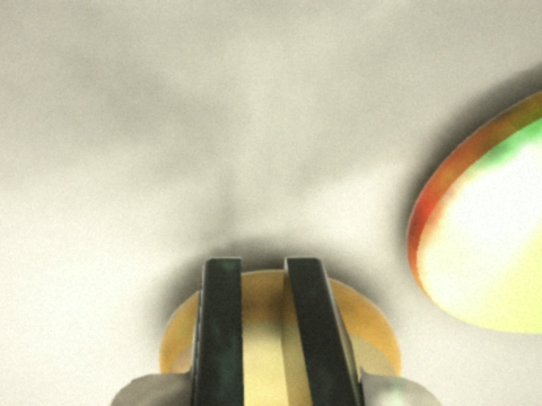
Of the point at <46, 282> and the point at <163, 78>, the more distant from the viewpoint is the point at <46, 282>.
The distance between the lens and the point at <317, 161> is 0.093 m.
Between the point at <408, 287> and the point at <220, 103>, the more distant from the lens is the point at <408, 287>.
